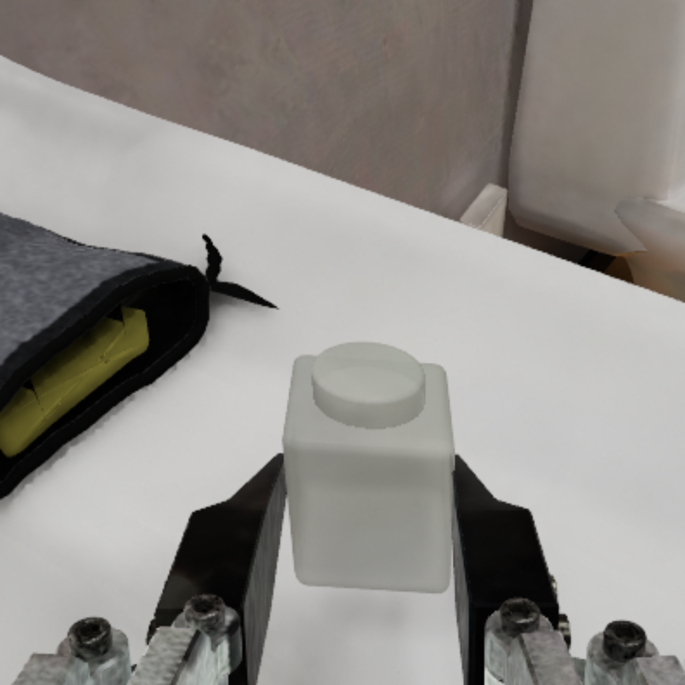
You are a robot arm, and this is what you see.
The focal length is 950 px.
| hand-frame displacement to the gray cloth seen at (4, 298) | Left: 11 centimetres, up: 0 centimetres and forward: 9 centimetres. |
